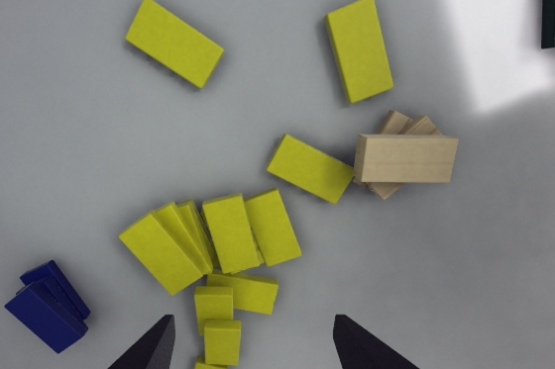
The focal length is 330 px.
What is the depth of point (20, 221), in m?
0.193
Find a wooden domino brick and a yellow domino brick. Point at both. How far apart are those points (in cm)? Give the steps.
Wooden domino brick: pixel (407, 155), depth ≈ 14.6 cm
Yellow domino brick: pixel (166, 27), depth ≈ 15.2 cm
Offset in the image plane ≈ 12.3 cm
Depth offset = 15.2 - 14.6 = 0.6 cm
Total distance = √(offset in the image plane² + depth offset²) = √(12.3² + 0.6²) = 12.3 cm
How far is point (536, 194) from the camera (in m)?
0.180
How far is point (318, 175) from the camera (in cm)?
17.1
